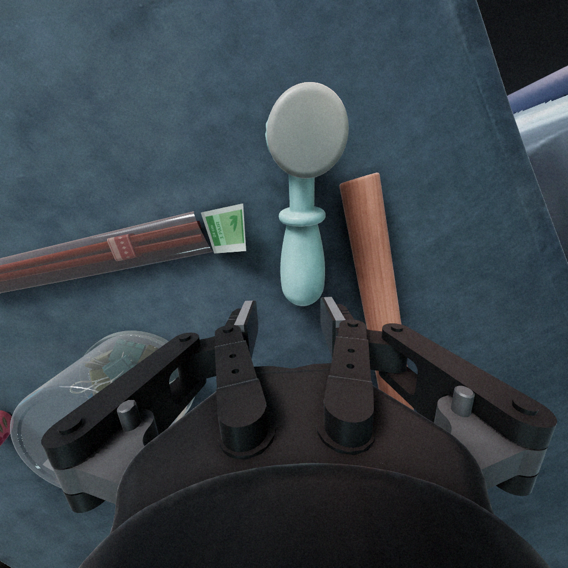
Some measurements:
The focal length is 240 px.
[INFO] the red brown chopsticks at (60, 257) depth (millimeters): 179
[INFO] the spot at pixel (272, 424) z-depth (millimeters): 64
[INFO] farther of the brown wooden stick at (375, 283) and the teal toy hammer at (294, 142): brown wooden stick
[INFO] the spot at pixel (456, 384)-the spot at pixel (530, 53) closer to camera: spot at pixel (456, 384)
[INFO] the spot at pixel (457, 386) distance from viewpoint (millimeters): 73
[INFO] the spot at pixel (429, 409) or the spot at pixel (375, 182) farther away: spot at pixel (375, 182)
